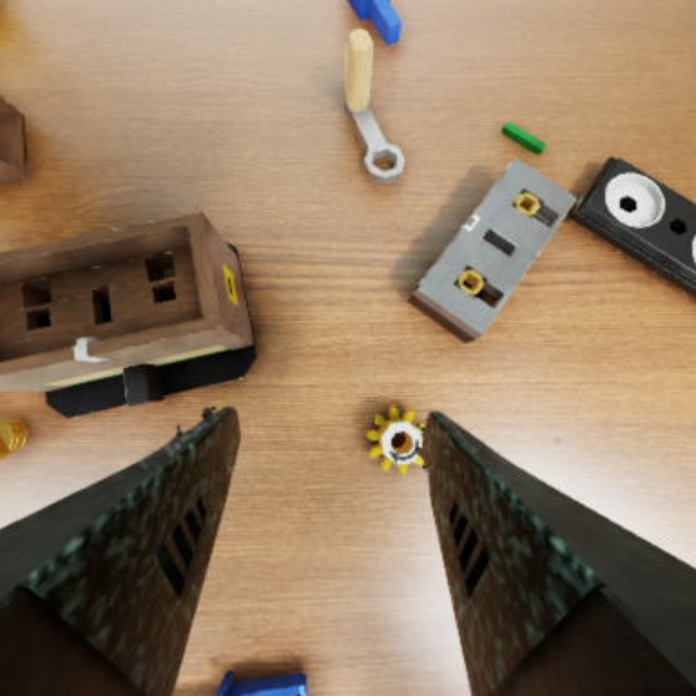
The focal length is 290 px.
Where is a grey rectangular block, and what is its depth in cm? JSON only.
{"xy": [475, 249], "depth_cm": 18.4}
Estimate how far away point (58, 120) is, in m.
0.224
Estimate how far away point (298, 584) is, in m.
0.177
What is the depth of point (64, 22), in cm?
23.9
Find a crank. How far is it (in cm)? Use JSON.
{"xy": [357, 84], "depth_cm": 20.0}
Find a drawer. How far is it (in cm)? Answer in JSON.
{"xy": [149, 386], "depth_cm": 17.4}
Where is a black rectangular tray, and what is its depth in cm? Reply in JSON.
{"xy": [644, 236], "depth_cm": 20.0}
